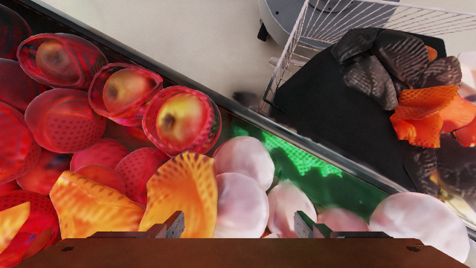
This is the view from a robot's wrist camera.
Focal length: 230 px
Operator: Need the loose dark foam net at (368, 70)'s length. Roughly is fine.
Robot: About 13 centimetres
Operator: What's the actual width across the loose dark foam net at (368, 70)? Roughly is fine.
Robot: About 6 centimetres
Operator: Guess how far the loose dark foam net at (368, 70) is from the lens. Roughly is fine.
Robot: About 49 centimetres
